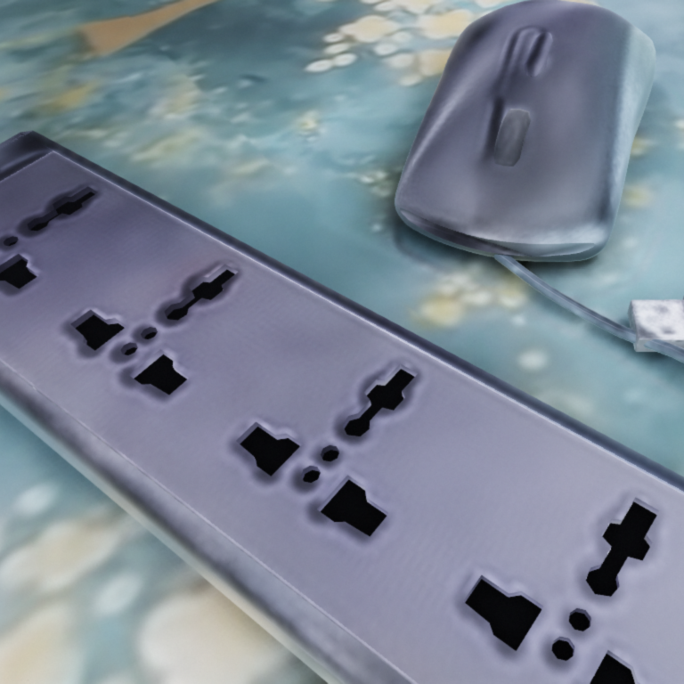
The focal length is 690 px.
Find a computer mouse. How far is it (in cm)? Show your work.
Location: (550, 114)
Edges: (430, 100), (629, 155)
Size in the image = sqrt((629 - 430)^2 + (155 - 100)^2) = 206 px
Physical size: about 5.4 cm
Distance = focal length * physical size / size in the image = 690 * 5.4 / 206 = 18.1 cm
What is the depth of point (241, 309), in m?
0.133
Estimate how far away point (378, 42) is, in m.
0.251
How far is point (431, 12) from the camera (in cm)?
26.5
